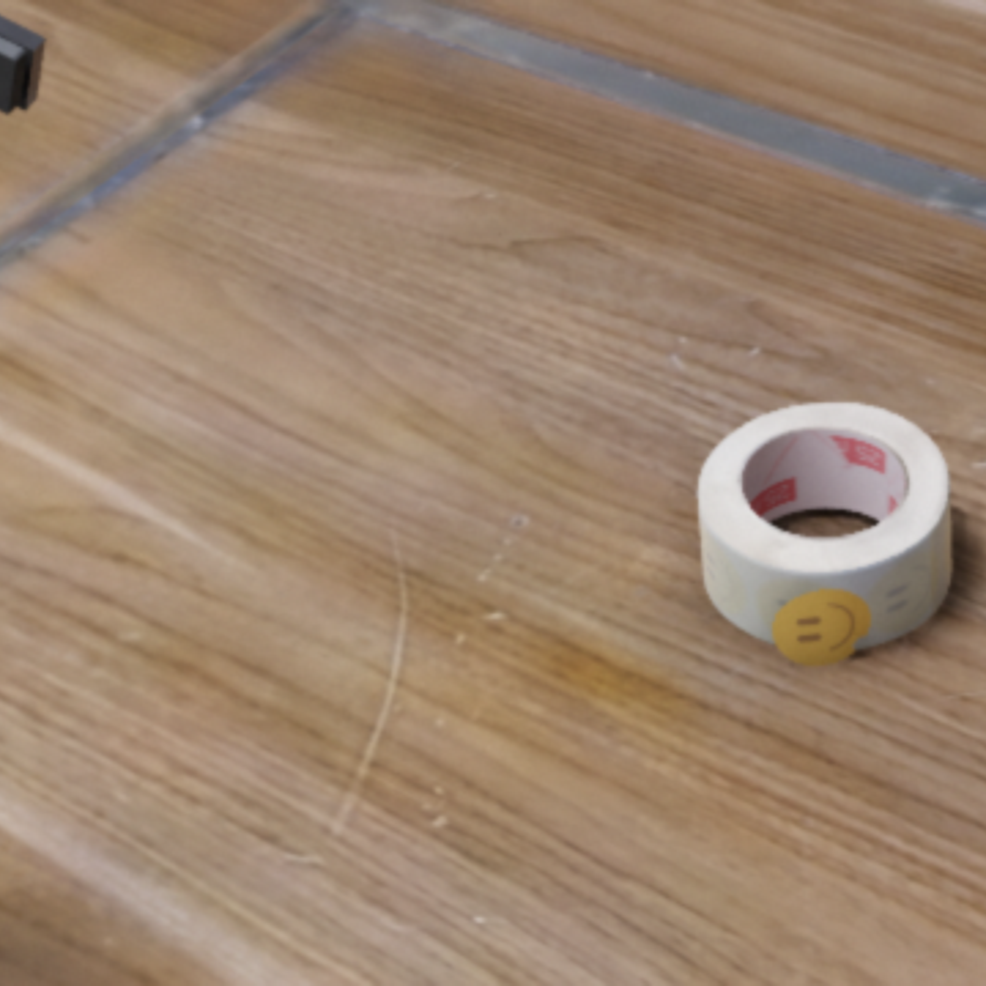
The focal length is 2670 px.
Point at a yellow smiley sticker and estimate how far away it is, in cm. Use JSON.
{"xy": [836, 625], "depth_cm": 68.3}
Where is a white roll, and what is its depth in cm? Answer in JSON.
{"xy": [732, 513], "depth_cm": 69.4}
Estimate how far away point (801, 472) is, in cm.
72.3
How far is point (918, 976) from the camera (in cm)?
61.3
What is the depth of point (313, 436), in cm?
78.8
